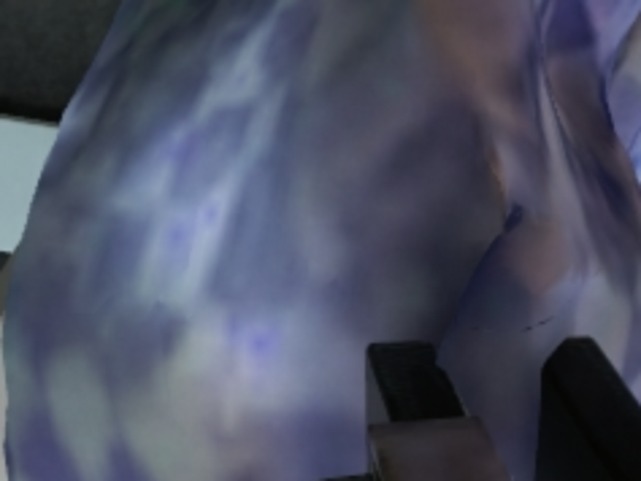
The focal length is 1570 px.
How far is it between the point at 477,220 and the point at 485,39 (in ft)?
0.063

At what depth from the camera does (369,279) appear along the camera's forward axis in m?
0.176

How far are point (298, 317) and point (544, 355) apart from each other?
0.111 feet

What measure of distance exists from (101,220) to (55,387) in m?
0.025

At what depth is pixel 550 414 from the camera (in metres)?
0.158

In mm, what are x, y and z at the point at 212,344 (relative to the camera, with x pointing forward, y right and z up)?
(193, -13, -13)

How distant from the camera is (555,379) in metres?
0.157

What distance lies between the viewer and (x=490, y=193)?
166 millimetres

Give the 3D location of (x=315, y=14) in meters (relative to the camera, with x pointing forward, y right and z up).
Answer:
(0.191, -0.001, 0.027)

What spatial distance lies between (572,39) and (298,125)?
40 mm

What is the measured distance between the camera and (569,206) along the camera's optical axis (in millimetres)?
171

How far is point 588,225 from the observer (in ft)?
0.583

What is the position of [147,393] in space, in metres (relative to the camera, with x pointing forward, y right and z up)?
(0.202, -0.022, -0.020)

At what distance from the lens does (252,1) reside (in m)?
0.206

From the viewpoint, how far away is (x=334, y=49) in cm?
18.4

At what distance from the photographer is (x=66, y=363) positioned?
0.704ft
